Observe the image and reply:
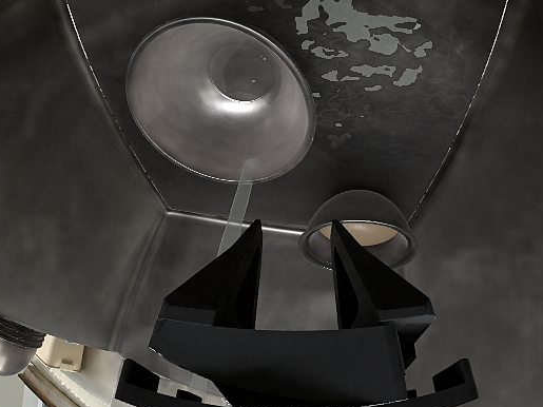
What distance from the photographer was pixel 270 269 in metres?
0.440

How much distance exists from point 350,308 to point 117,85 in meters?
0.369

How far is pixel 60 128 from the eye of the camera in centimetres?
24.3

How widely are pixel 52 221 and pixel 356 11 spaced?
1.389 ft

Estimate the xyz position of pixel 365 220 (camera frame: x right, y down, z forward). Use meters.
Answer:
(0.101, 0.019, 0.258)

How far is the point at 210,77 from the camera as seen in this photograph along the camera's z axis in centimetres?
25.4

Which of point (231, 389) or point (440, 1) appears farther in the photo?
point (440, 1)

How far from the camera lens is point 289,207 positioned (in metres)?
0.424

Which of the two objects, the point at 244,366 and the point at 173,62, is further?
the point at 173,62

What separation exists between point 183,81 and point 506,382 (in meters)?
0.413

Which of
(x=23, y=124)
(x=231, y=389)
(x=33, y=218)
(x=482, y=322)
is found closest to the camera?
(x=231, y=389)

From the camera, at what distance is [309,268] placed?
17.06 inches

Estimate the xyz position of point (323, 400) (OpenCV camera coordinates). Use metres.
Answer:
(0.011, 0.046, 0.046)

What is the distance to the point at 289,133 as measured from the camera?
24.4 cm

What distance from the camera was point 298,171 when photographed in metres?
0.352

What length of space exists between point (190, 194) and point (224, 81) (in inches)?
10.11

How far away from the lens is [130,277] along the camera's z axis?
1.392 ft
